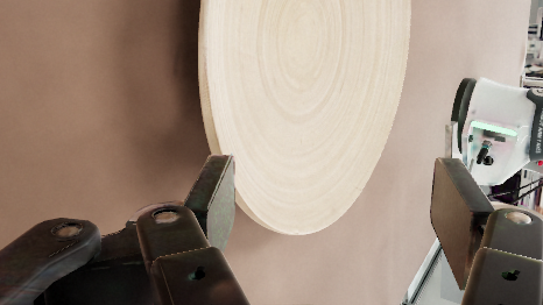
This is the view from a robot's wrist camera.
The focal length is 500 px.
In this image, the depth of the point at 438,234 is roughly 142 mm.
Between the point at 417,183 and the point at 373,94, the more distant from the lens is the point at 417,183.
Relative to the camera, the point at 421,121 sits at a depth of 721 mm.
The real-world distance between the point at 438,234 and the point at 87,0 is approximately 205 mm.
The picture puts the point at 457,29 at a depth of 799 mm.
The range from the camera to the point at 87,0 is 255 mm.
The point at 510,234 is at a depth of 95 mm.
